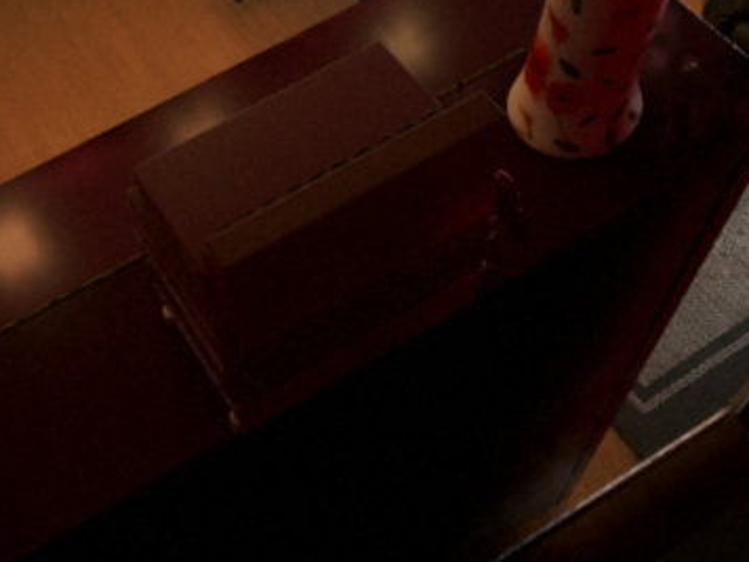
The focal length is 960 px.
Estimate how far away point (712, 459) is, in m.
2.12
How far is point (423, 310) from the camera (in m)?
0.85
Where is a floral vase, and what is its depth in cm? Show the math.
Position in the image: (567, 62)
Edge pixels: (530, 52), (637, 79)
Span in pixels = sqrt((637 - 530)**2 + (79 - 52)**2) = 110 px
Physical span ~ 10.5 cm
Depth = focal length * physical span / span in pixels = 960 * 10.5 / 110 = 91.6 cm
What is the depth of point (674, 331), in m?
2.27
